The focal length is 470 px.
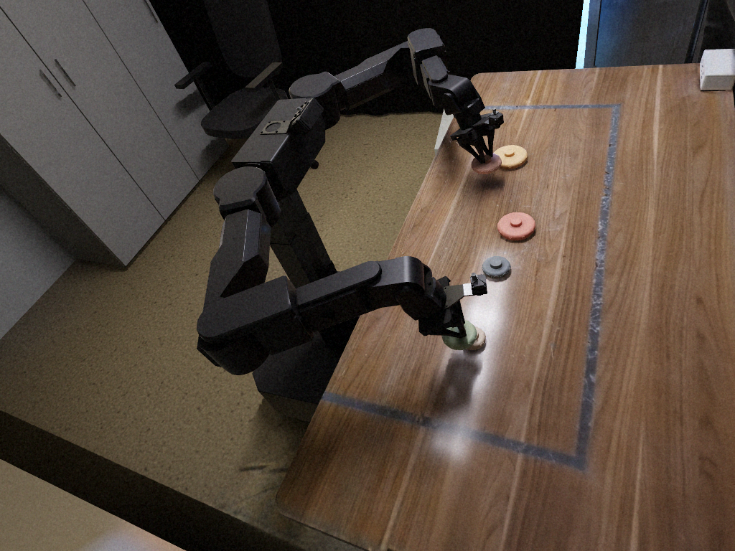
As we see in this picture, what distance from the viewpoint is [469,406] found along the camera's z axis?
0.864 meters

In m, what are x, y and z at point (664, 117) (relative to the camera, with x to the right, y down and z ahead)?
(0.789, -0.421, 1.244)

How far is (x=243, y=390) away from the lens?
2.073 metres

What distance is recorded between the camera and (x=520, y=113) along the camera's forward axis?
1.417 metres

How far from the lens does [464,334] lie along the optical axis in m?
0.870

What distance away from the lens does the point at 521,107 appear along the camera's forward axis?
4.715 feet

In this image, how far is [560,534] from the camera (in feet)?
2.300

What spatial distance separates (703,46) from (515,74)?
1.737ft

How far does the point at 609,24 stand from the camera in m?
2.417

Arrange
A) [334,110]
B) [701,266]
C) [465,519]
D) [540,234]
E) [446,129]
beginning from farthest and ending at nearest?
[446,129], [334,110], [540,234], [701,266], [465,519]

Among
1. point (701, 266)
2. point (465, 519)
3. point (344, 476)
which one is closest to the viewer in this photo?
point (465, 519)

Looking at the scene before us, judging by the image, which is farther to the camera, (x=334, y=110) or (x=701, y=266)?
(x=334, y=110)

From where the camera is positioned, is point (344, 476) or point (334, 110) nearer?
point (344, 476)

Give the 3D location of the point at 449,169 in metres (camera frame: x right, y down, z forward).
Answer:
(0.233, -0.300, 1.328)

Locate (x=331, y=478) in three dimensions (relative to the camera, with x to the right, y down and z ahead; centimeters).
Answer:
(-6.4, 36.5, 84.1)

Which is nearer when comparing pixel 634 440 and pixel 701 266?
pixel 634 440

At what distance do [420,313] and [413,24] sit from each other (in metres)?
2.474

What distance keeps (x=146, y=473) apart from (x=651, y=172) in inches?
81.69

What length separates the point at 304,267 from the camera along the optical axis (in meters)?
1.448

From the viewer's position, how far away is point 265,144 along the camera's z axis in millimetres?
1086

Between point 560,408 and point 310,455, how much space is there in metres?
0.461

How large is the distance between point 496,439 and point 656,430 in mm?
253

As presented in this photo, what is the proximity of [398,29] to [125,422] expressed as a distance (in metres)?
2.575
